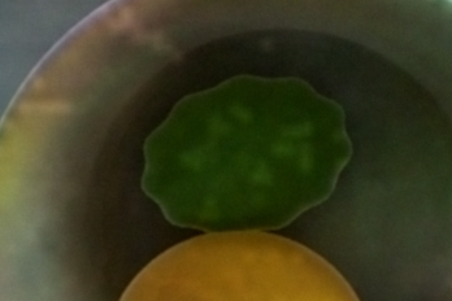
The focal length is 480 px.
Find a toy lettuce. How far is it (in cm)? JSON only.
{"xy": [268, 166], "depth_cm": 10.0}
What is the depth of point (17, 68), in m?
0.158
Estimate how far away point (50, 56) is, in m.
0.076
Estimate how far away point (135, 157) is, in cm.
13.7
